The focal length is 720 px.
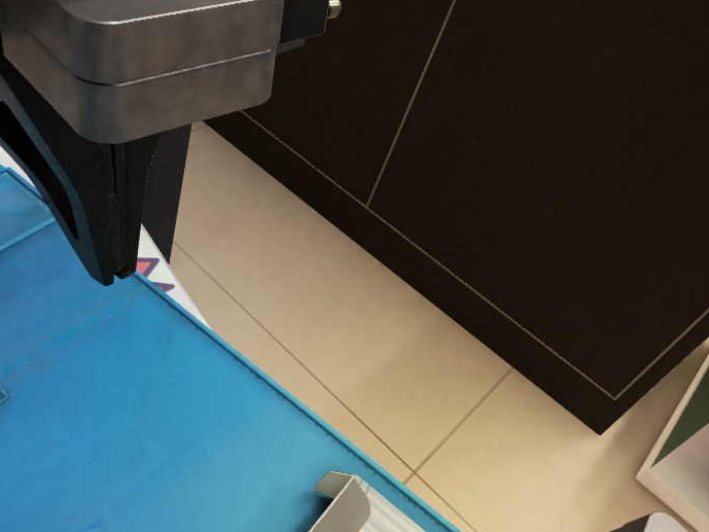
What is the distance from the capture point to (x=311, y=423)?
1.068 ft

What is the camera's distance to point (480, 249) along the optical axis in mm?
947

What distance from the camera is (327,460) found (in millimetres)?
316

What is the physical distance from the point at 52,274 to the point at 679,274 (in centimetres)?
67.8

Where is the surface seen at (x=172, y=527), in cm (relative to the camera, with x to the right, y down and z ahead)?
(-7.0, 10.1, 27.8)

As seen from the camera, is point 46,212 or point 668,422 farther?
point 668,422

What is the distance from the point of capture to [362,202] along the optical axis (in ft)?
3.392

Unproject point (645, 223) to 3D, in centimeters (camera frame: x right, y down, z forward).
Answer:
(31.8, -4.6, 79.3)

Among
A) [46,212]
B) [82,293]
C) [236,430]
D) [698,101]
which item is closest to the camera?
[236,430]

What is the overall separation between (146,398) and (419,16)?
0.654 m

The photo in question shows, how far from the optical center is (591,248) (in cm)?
84.8

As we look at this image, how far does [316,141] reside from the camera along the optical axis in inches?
40.64

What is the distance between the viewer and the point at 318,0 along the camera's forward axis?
14.9 cm

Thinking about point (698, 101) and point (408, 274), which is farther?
point (408, 274)

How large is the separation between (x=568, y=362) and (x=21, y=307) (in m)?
0.766

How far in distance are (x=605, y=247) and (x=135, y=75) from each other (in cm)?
78.9

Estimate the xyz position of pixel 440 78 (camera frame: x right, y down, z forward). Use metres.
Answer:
(0.103, -0.223, 0.861)

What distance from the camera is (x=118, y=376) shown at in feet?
1.026

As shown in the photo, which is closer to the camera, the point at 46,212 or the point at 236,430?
the point at 236,430

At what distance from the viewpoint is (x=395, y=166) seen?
0.966 m

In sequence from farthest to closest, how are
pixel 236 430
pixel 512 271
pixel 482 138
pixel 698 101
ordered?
1. pixel 512 271
2. pixel 482 138
3. pixel 698 101
4. pixel 236 430

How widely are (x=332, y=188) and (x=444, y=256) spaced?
0.196 m

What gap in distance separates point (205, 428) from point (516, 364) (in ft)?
2.479
